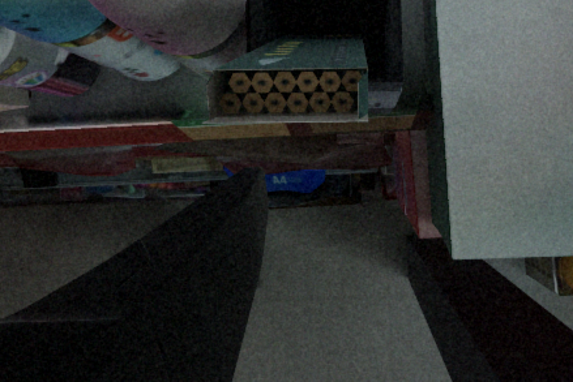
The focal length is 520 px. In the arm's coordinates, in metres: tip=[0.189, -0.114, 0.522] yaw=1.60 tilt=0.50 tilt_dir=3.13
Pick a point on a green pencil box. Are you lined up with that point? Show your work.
Green pencil box: at (285, 89)
Where the gripper would land: (370, 164)
Gap right in the picture ≈ -0.036 m
Gap up in the picture ≈ 0.029 m
Picture right, in the arm's axes = (cos(yaw), sin(yaw)) = (cos(1.60), sin(1.60)) = (-0.029, 1.000)
Picture up, in the arm's axes = (-sin(yaw), cos(yaw)) = (-1.000, -0.029)
Move = gap right × picture right + gap up × picture up = -0.036 × (-0.029, 1.000) + 0.029 × (-1.000, -0.029) = (-0.028, -0.037) m
Goal = tip + move = (0.189, -0.114) + (-0.028, -0.037) = (0.161, -0.151) m
Distance to move = √((-0.028)² + (-0.037)²) = 0.046 m
Lined up (within 0.02 m)? 0.046 ≥ 0.02, so no
